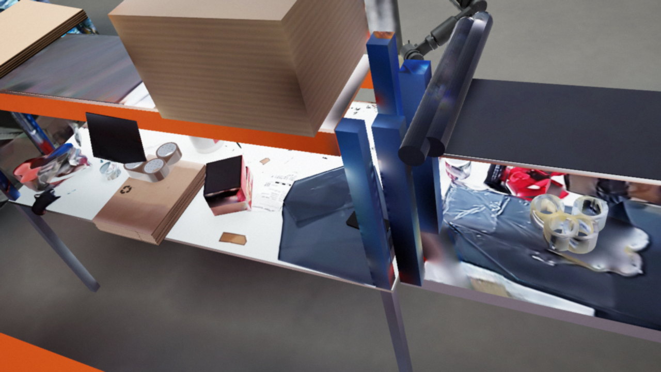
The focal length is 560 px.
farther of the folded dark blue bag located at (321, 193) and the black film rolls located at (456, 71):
the folded dark blue bag
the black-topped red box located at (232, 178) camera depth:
2.1 meters
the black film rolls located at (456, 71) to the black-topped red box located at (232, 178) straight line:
1.0 meters
